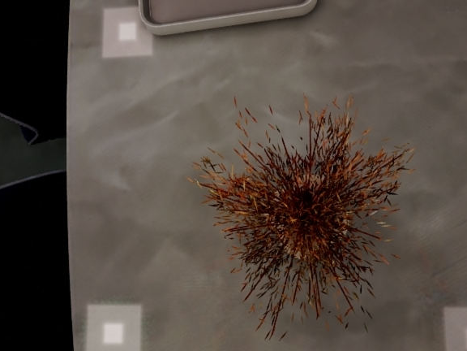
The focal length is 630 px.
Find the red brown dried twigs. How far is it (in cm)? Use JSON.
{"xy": [303, 217], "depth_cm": 79.9}
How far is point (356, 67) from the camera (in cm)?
90.4
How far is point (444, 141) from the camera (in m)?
0.867
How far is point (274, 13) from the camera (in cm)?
91.1
